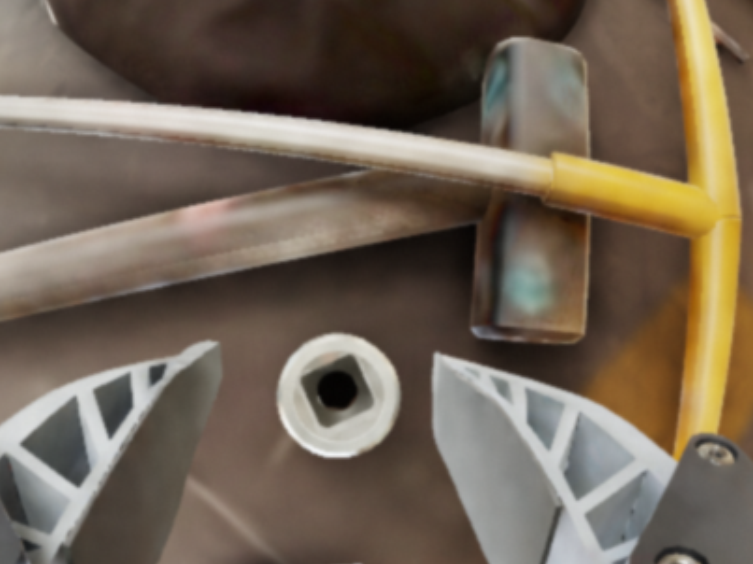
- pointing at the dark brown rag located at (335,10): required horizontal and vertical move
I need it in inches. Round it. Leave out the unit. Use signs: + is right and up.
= (0, 3)
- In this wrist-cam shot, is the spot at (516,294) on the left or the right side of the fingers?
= right
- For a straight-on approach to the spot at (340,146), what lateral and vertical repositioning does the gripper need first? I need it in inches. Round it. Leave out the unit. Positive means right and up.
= (0, 2)
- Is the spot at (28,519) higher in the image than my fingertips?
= no
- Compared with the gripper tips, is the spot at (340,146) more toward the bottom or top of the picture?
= top
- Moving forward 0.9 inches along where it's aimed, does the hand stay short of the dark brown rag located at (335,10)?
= yes
